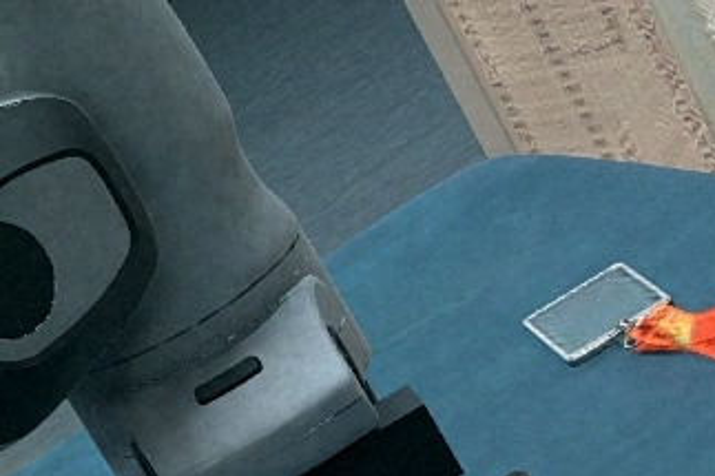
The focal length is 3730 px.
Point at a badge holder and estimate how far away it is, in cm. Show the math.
Pixel: (607, 293)
Endpoints: (551, 350), (655, 286)
Apparent span = √((655 − 551)² + (350 − 286)²) = 122 px
True span ≈ 5.6 cm
Depth = focal length × true span ÷ apparent span = 3730 × 5.6 ÷ 122 = 171.2 cm
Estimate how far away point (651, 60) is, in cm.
240.8
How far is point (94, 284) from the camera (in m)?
1.048
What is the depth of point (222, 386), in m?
1.086
